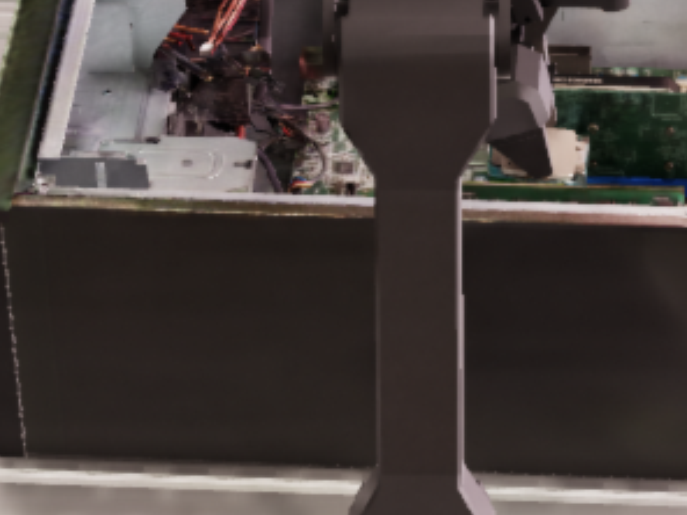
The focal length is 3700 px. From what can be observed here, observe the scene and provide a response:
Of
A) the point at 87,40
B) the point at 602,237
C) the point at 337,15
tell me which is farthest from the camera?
the point at 87,40

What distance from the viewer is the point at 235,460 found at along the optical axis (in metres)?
1.97

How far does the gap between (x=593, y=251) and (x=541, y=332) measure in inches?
2.38

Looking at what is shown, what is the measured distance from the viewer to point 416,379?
1.68 metres

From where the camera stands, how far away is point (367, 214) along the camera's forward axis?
1.86m

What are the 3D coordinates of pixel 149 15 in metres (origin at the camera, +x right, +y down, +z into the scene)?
(-0.108, -0.135, 2.056)

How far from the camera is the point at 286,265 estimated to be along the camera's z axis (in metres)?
1.89

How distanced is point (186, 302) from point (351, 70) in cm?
31.3

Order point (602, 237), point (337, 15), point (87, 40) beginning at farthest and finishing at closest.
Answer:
point (87, 40) > point (602, 237) > point (337, 15)

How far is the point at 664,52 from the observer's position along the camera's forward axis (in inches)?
86.85

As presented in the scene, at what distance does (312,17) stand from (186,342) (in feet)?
1.15

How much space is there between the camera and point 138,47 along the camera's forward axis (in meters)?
2.07

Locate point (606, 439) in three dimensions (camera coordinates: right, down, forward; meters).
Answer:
(0.138, 0.095, 1.943)

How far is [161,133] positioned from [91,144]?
0.129 ft

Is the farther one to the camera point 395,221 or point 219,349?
point 219,349

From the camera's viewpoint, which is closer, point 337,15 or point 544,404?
point 337,15

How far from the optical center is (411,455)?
1685 mm

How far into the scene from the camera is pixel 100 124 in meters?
2.04

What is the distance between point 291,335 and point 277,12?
0.35 m

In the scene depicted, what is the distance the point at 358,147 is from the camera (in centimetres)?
164.1

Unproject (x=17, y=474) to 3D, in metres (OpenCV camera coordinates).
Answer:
(-0.175, 0.116, 1.980)

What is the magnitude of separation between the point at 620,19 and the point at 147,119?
0.32m

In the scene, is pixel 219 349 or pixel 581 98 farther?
pixel 581 98
